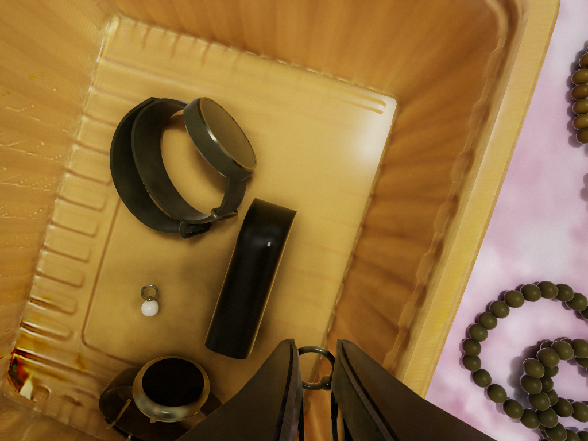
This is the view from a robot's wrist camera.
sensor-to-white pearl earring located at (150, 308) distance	0.17 meters.
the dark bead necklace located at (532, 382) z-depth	0.16 meters.
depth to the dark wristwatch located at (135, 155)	0.16 meters.
